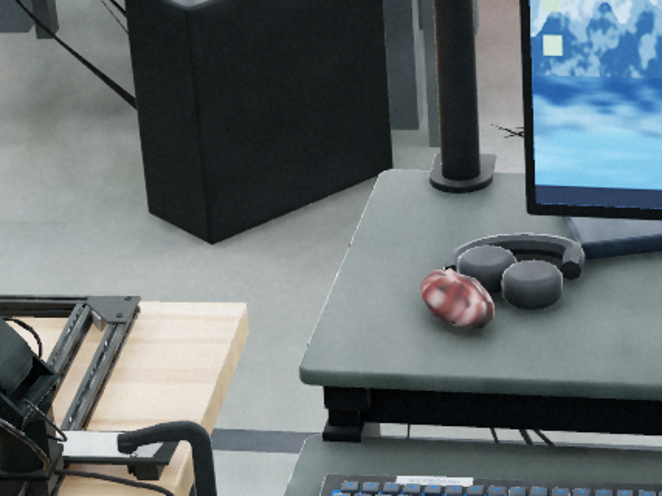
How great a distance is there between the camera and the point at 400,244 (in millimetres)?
2400

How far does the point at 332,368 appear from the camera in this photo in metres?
2.18

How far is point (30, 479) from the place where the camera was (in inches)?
88.41

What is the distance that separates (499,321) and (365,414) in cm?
15.8

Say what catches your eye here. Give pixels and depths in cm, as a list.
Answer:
- headphones (479,253): 229.8 cm

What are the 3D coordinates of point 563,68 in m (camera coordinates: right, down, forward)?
(0.213, -0.164, 2.120)

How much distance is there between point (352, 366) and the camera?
217.7 centimetres

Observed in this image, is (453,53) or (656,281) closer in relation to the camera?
(656,281)

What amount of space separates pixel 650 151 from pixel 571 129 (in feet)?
0.25

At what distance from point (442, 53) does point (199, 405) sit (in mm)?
451

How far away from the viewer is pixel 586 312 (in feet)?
7.35

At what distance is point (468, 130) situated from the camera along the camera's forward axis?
2483 mm

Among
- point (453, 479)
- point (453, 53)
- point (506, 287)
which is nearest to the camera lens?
point (453, 479)

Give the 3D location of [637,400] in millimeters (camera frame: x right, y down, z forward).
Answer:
(287, 143, 2165)

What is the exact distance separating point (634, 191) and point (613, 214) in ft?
0.11

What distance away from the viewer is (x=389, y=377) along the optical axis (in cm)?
216.0

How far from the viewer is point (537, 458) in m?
2.18

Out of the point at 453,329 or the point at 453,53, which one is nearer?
the point at 453,329
